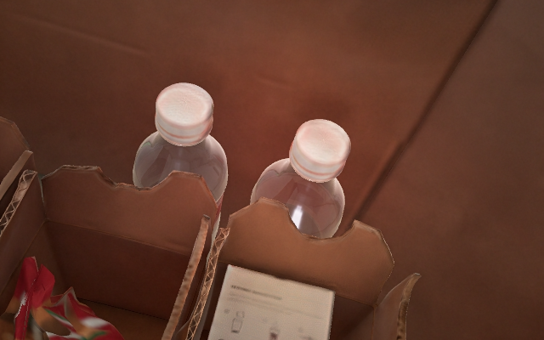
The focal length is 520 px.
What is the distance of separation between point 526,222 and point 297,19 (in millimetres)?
182

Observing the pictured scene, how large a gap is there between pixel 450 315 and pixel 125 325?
0.870ft

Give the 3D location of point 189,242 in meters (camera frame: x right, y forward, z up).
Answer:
(-0.053, 0.338, -0.047)

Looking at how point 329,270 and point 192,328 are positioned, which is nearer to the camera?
point 192,328

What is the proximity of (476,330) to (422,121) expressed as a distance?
179 mm

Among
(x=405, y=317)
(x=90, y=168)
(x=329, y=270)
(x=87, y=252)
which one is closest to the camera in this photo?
(x=405, y=317)

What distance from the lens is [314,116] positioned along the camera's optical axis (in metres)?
0.35

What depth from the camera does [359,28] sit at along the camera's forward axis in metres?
0.29

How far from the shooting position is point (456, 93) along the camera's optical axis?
0.985 ft

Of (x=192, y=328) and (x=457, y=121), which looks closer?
(x=192, y=328)

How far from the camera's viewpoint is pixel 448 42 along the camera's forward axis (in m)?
0.28

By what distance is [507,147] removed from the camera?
0.30m

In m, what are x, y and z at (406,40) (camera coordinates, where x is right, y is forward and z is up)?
(0.073, 0.286, 0.071)

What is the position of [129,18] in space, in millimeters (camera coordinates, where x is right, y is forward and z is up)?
(-89, 328, 95)

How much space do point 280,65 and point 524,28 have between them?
5.41 inches

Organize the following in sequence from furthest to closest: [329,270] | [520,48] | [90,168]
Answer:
1. [329,270]
2. [90,168]
3. [520,48]

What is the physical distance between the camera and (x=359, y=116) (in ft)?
1.12

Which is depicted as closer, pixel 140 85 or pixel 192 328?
pixel 192 328

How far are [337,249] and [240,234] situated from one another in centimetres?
6.1

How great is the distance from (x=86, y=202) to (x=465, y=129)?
234 mm

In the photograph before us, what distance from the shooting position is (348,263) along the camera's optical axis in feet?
1.08

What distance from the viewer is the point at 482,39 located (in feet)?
0.89

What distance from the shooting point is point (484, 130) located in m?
0.30
